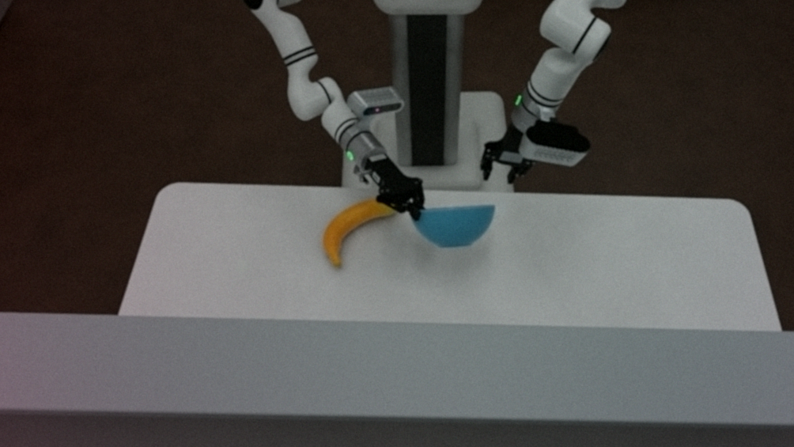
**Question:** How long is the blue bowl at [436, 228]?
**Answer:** 0.12m

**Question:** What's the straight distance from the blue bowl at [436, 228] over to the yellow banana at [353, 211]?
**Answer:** 0.27m

